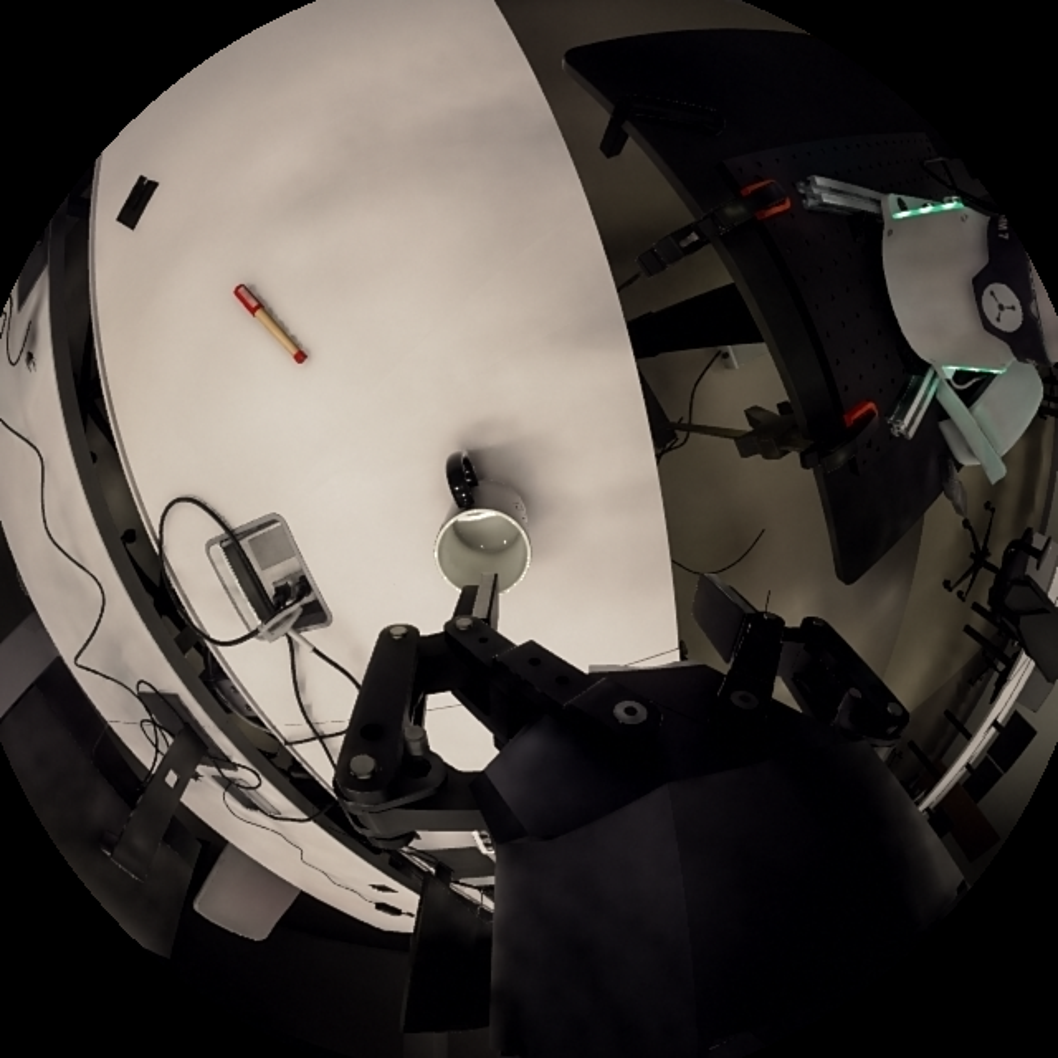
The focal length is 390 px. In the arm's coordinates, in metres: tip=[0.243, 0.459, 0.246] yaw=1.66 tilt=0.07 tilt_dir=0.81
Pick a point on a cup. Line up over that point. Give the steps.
Cup: at (495, 546)
Going straight down, the gripper lands at: (543, 465)
Gap right in the image ≈ -0.049 m
Gap up in the image ≈ -0.088 m
Image right, in the arm's axes = (cos(yaw), sin(yaw)) = (cos(1.66), sin(1.66)) = (-0.089, 0.996)
Image up, in the arm's axes = (-sin(yaw), cos(yaw)) = (-0.996, -0.089)
Move = gap right × image right + gap up × image up = -0.049 × (-0.089, 0.996) + (-0.088) × (-0.996, -0.089) = (0.092, -0.041) m
Goal = tip + move = (0.243, 0.459) + (0.092, -0.041) = (0.335, 0.418) m
Length of the move = √(0.092² + (-0.041)²) = 0.101 m
Lined up before the move (within 0.02 m)? 0.101 ≥ 0.02, so no
